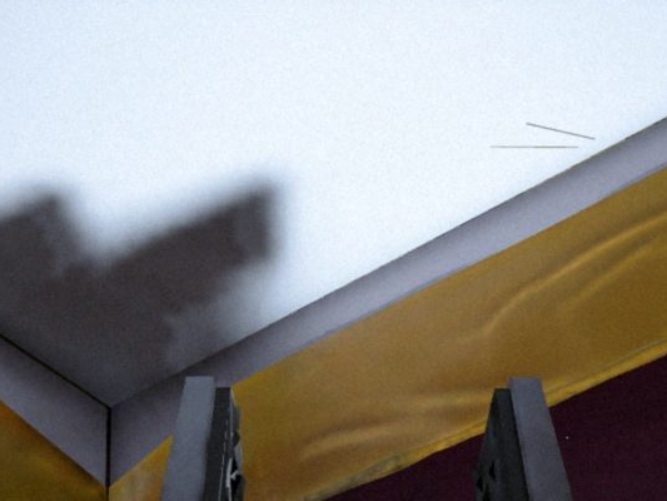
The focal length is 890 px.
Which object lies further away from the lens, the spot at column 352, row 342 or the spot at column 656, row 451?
It's the spot at column 656, row 451.
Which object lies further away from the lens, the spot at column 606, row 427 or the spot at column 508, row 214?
It's the spot at column 606, row 427.
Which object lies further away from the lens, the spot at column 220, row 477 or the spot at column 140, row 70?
It's the spot at column 140, row 70.
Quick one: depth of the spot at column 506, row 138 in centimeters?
Somewhere near 17.4 centimeters.
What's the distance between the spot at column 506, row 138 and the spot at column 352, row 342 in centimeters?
Estimated: 5.3 centimeters.
